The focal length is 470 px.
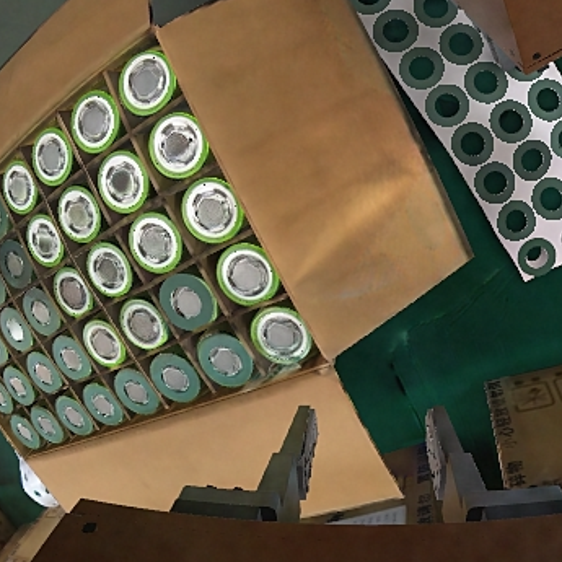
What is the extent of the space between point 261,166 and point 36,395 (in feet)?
0.815

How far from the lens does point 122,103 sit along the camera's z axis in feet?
0.705

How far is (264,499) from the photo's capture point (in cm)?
11.1

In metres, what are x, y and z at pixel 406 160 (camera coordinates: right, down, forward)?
(0.062, -0.062, 0.227)

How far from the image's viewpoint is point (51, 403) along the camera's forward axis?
31.4cm

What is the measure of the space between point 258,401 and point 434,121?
0.747 feet

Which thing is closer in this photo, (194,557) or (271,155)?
(194,557)

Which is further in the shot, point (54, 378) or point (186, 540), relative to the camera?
point (54, 378)

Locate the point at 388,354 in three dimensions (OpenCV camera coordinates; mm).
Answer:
(92, 63, 391)

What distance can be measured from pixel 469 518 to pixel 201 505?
0.069m

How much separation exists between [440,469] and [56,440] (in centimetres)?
30.6

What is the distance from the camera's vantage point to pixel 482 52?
0.287 meters

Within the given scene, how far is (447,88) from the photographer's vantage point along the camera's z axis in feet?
0.993

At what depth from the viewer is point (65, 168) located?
0.780ft

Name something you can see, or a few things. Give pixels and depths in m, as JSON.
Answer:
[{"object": "battery cells", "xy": [8, 259], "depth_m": 0.274}]

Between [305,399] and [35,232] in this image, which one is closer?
[305,399]

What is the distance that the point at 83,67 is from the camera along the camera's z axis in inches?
8.31

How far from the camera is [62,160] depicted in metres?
0.238
